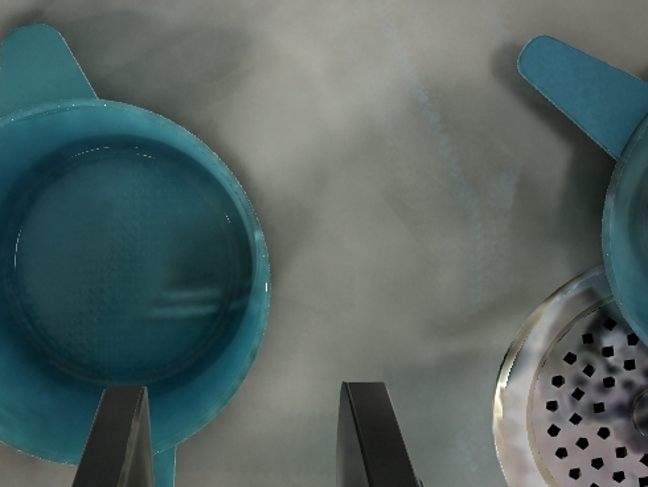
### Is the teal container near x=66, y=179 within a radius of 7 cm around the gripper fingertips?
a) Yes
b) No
b)

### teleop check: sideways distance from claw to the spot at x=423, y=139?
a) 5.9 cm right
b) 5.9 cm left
a)

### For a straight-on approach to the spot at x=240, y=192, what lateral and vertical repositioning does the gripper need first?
0.1 cm left and 1.9 cm up

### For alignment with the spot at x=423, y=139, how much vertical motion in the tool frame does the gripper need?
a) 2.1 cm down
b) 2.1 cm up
b)

